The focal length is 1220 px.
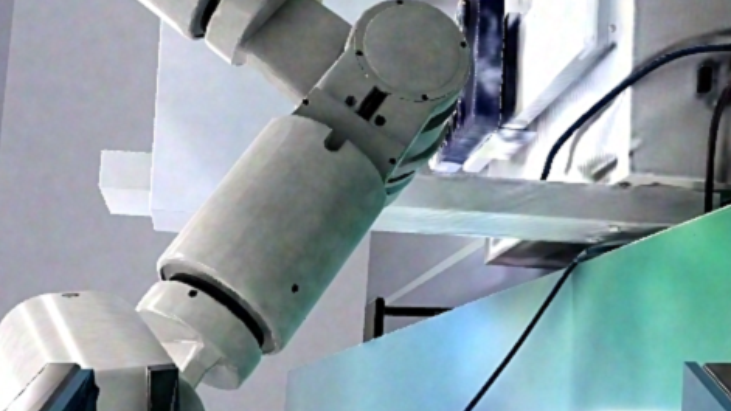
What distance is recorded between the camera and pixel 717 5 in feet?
3.383

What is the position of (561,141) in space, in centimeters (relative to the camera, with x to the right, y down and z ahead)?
(15.5, -5.0, 97.8)

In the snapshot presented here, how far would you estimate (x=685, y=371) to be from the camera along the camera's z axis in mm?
196

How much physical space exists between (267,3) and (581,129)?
0.526 m

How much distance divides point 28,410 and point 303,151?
15.87 inches

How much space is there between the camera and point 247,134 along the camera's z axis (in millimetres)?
979

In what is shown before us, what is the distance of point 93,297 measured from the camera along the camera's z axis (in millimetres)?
370

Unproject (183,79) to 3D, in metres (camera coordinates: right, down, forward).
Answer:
(-0.144, -0.100, 0.980)

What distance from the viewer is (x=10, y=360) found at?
0.337 meters

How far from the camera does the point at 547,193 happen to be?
3.341 ft

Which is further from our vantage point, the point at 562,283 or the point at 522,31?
the point at 522,31

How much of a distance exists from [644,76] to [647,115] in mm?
33

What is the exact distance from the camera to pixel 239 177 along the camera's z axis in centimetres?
57.2

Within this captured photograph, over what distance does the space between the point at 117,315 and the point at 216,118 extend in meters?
0.638

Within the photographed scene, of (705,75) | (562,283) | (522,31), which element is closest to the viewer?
(705,75)

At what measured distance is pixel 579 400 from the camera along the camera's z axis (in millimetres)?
1067

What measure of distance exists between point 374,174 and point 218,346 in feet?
0.381

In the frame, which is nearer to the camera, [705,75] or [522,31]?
[705,75]

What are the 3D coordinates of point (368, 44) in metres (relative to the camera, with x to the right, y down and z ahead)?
(0.002, -0.082, 0.633)

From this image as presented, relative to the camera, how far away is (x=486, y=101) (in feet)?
4.102

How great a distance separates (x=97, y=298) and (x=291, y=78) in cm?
33.4

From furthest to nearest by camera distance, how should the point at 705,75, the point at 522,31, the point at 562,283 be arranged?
the point at 522,31, the point at 562,283, the point at 705,75
